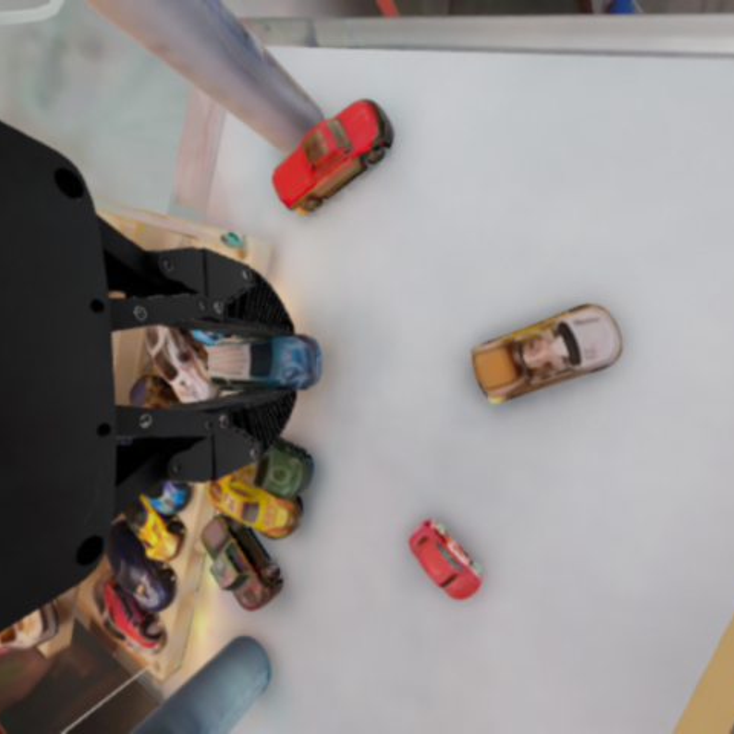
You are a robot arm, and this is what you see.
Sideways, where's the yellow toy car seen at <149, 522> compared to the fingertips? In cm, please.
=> About 10.3 cm to the left, I think.
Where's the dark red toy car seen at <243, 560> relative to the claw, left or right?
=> I'm going with left.
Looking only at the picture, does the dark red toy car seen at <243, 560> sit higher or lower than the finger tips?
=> In the picture, the dark red toy car seen at <243, 560> appears lower than the finger tips.
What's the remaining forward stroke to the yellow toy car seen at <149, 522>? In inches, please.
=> Close to 1.2 in.
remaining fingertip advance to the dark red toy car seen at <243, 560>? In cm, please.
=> About 2.3 cm.
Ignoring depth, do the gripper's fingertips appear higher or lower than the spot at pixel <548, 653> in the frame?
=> The gripper's fingertips are higher in the frame.
